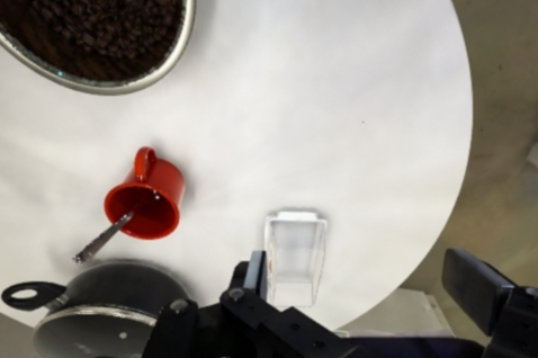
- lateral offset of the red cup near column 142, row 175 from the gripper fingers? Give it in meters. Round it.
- 0.21 meters left.
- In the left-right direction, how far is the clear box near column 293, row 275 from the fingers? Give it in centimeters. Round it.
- 2 centimeters left.
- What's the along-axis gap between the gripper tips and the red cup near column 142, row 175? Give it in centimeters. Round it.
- 23 centimeters.
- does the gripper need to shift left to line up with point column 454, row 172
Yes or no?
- No.
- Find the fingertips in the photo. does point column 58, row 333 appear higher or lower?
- Lower.
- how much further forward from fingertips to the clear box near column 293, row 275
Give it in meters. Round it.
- 0.29 meters.
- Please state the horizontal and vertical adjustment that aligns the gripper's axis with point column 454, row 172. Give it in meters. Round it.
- 0.23 meters right, 0.02 meters down.
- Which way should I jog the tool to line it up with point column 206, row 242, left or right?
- Left.
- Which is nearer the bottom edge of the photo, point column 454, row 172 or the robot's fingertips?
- The robot's fingertips.
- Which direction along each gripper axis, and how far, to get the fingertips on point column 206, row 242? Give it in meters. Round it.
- 0.17 meters left, 0.15 meters down, 0.35 meters forward.
